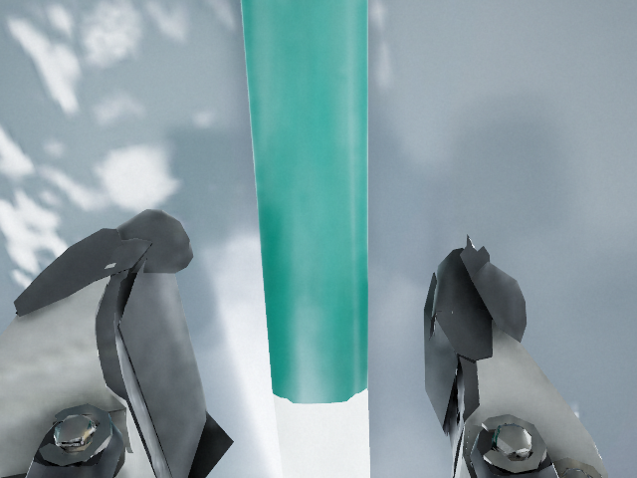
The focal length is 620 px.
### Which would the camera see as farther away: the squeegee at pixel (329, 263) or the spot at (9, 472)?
The squeegee at pixel (329, 263).

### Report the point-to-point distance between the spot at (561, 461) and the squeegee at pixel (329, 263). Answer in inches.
2.0 inches.

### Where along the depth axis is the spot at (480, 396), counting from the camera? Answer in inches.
3.8 inches.

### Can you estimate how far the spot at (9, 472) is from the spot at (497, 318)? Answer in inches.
3.1 inches.

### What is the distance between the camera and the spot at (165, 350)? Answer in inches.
4.1 inches.

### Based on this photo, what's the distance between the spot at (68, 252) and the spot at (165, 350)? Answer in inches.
0.9 inches.

